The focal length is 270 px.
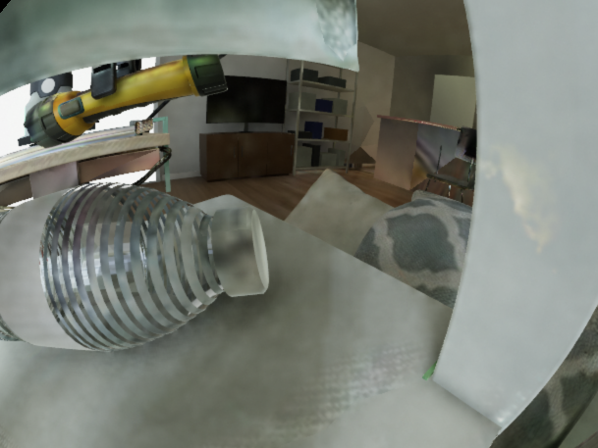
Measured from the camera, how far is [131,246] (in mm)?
71

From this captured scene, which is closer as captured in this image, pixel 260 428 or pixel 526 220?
pixel 526 220

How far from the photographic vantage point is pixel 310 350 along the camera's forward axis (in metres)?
0.082

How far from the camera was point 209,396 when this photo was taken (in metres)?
0.066

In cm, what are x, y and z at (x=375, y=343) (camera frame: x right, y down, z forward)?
(2.6, 4.0, 8.0)

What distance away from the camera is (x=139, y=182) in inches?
19.67

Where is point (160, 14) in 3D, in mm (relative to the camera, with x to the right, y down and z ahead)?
(-21, -33, 28)

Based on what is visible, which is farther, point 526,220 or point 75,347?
point 75,347

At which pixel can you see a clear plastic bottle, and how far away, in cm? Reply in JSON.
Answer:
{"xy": [81, 243], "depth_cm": 6.4}

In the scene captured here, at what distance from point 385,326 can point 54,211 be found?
0.420ft

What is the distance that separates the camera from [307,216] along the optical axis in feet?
1.711

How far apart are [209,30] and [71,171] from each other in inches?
23.47

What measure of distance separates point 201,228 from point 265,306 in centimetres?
4.2

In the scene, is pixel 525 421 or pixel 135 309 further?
pixel 525 421

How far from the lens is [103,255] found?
0.217 ft

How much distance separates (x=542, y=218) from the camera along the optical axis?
0.098 ft

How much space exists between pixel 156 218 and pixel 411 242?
0.889 ft

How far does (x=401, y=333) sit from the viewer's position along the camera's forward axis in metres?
0.082
